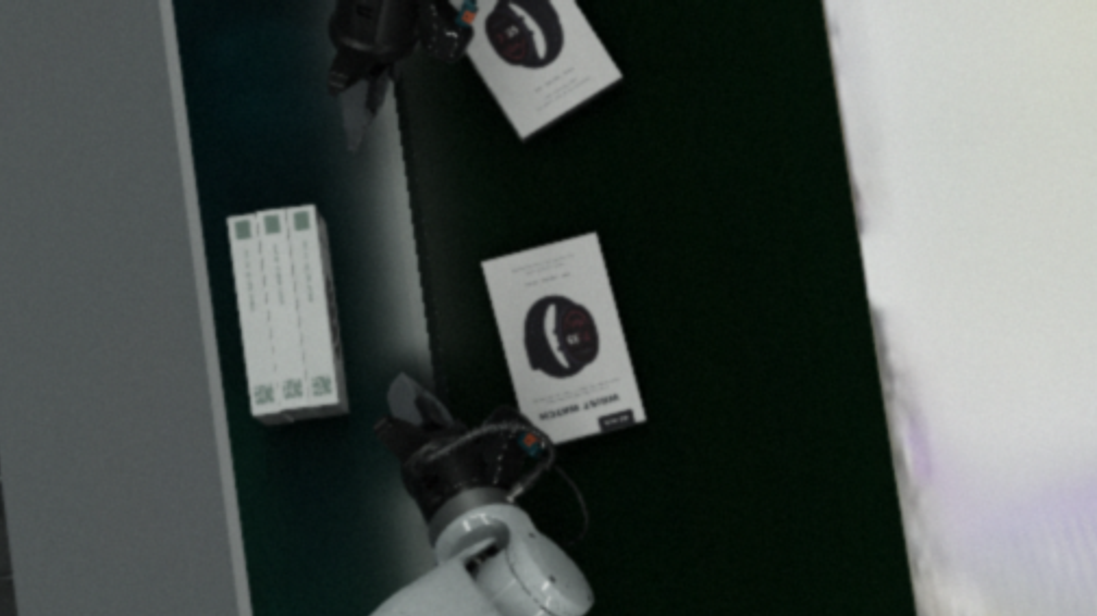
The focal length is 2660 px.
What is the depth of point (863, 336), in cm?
221.9
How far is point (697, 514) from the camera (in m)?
2.210
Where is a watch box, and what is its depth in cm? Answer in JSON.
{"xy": [244, 277], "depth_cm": 213.6}
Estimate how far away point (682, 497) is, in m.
2.212
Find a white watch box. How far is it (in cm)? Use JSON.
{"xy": [551, 360], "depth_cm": 220.2}
